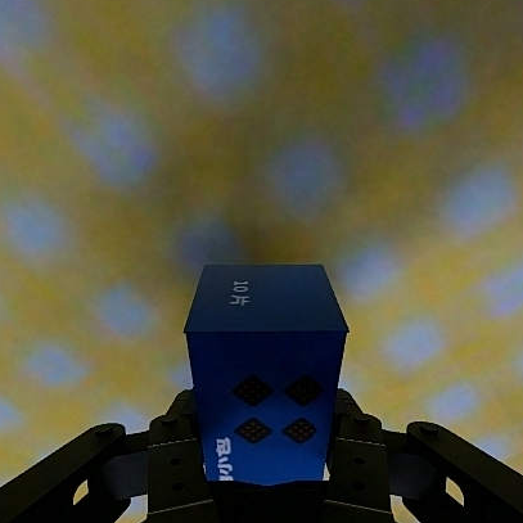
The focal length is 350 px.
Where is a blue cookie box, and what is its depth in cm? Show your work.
Pixel: (257, 334)
Endpoints: (191, 375), (340, 375)
Apparent span = 340 - 191 = 149 px
Real span ≈ 4.5 cm
Distance = focal length * real span / apparent span = 350 * 4.5 / 149 = 10.6 cm
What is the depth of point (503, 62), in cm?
13.6
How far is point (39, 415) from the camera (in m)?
0.217
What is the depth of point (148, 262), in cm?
17.2
